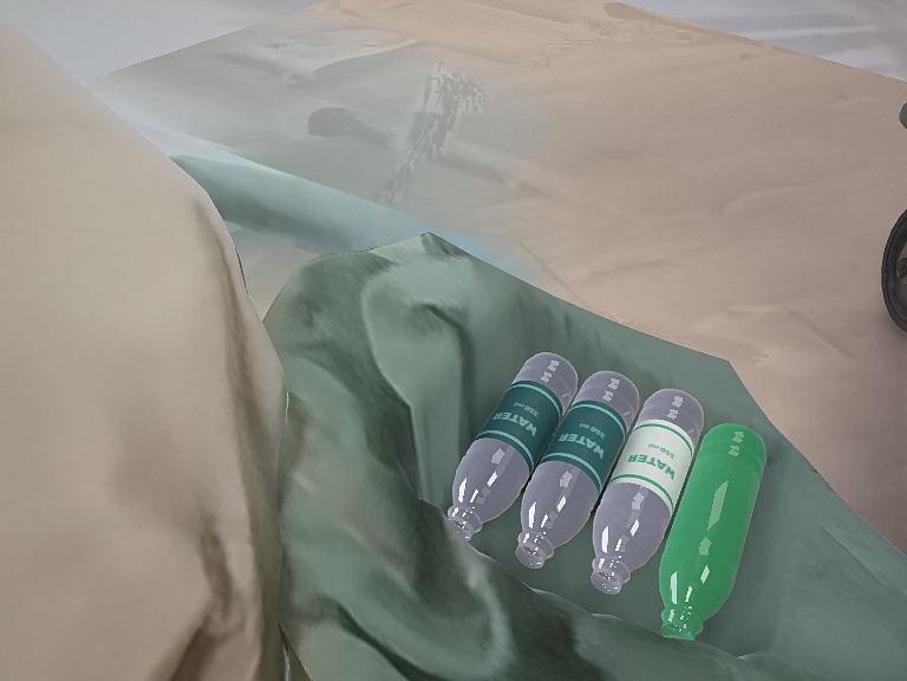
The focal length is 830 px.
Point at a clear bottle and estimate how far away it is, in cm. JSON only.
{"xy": [653, 446], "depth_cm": 64.5}
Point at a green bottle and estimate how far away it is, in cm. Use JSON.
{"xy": [717, 472], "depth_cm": 63.1}
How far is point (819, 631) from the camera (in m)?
0.503
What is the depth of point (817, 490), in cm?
64.5
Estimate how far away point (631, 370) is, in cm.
73.3
